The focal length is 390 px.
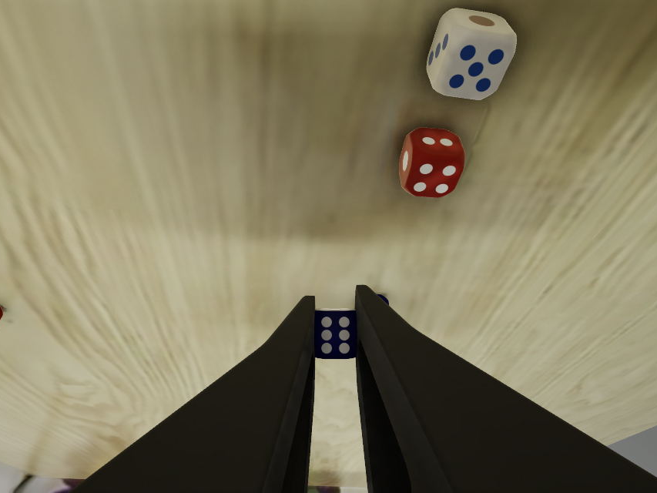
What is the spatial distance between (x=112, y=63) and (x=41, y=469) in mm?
534

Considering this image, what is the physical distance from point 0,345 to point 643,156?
29.5 cm

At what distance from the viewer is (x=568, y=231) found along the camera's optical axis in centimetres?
13.9

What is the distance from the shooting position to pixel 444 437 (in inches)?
1.53

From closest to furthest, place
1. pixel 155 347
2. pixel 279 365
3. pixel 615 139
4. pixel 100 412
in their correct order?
pixel 279 365
pixel 615 139
pixel 155 347
pixel 100 412

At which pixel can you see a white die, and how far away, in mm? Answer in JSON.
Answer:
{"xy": [455, 62], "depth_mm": 80}

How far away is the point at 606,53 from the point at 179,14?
0.099m

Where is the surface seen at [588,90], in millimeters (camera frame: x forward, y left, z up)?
(99, -66, 40)

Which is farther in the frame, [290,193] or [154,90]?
[290,193]

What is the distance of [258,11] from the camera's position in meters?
0.086

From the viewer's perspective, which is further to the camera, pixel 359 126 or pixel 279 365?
pixel 359 126

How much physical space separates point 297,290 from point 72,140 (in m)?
0.096

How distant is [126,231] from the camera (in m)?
0.140

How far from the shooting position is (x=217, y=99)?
0.101 m

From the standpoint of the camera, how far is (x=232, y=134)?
109 millimetres

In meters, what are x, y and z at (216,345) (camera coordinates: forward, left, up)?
(0.207, 0.060, -0.053)

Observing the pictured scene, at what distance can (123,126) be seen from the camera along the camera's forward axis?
0.108 m

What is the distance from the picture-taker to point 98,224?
137 mm
